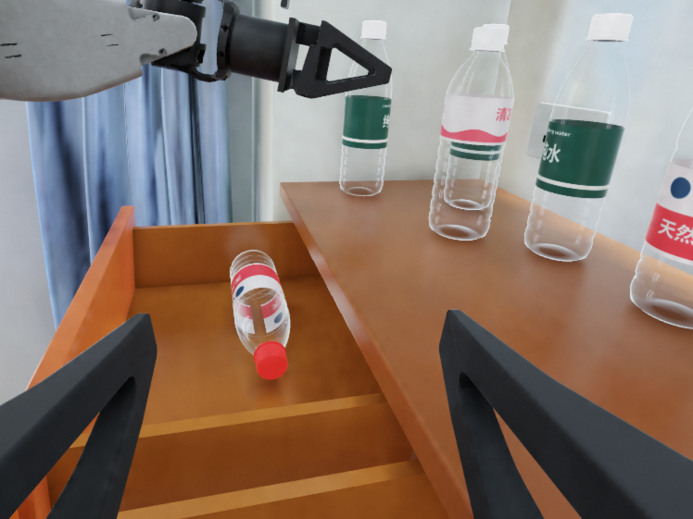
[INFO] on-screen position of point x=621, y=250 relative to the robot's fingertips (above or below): above
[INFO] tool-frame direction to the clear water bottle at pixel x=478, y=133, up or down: down
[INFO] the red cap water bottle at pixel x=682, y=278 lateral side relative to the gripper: right
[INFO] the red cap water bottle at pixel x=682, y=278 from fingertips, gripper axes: right by 272mm, down by 122mm, forward by 166mm
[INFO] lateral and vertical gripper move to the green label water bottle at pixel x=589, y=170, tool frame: right by 257mm, down by 90mm
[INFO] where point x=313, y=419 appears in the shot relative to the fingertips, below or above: below
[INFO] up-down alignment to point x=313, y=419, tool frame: down by 194mm
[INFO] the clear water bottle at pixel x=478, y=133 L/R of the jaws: right
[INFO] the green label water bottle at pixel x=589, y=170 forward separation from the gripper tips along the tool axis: 281mm
